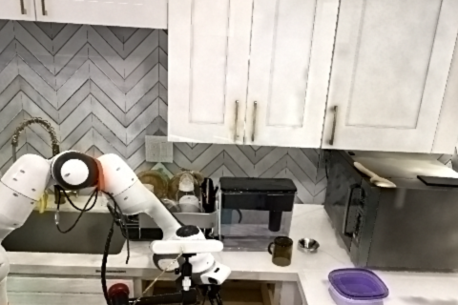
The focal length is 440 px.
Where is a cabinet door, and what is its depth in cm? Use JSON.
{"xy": [403, 22], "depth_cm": 157.8}
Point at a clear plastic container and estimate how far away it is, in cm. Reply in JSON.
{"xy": [254, 230], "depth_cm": 164.3}
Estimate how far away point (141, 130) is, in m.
2.00
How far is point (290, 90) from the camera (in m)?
1.65
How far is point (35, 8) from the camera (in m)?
1.51
